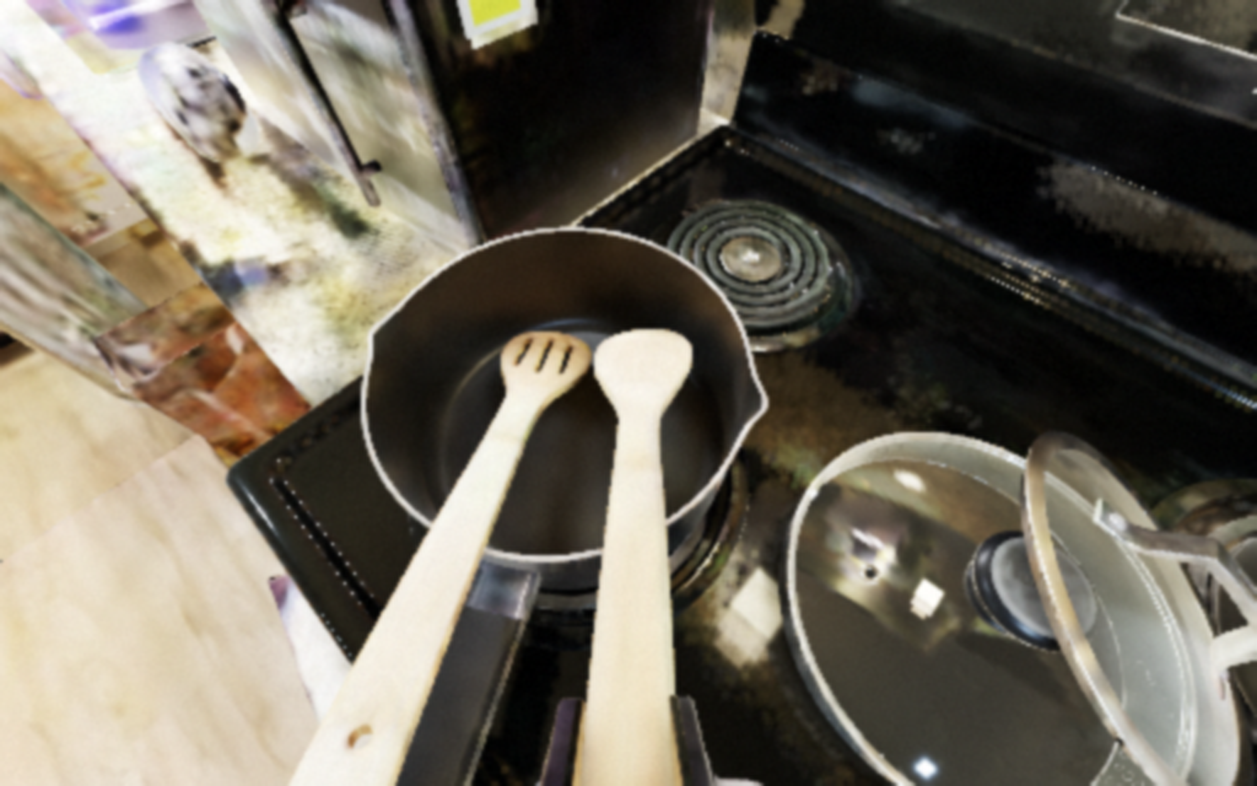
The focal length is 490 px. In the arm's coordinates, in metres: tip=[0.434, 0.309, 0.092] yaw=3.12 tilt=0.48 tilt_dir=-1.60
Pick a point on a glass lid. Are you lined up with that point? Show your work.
Glass lid: pixel (1155, 674)
Spot straight below the gripper: (626, 706)
Offset right in the picture ≈ 0.227 m
Offset up in the picture ≈ 0.015 m
Picture right, in the arm's axes = (cos(yaw), sin(yaw)) = (cos(3.12), sin(3.12)) = (-1.000, 0.022)
Picture up, in the arm's axes = (-sin(yaw), cos(yaw)) = (-0.022, -1.000)
Move = offset right * picture right + offset up * picture up = 0.227 * (-1.000, 0.022) + 0.015 * (-0.022, -1.000) = (-0.227, -0.010) m
Goal = tip + move = (0.434, 0.309) + (-0.227, -0.010) = (0.207, 0.299) m
Length of the move = sqrt((-0.227)^2 + (-0.010)^2) = 0.227 m
Lined up (within 0.02 m)? 0.227 >= 0.02, so no
